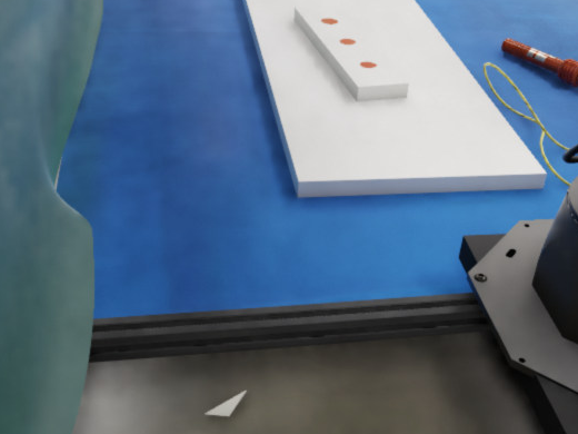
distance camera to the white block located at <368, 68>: 32.9 inches
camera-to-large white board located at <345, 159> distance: 28.0 inches
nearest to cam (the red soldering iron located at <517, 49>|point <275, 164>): point <275, 164>
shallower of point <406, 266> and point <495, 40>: point <406, 266>
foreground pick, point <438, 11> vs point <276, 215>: point <276, 215>
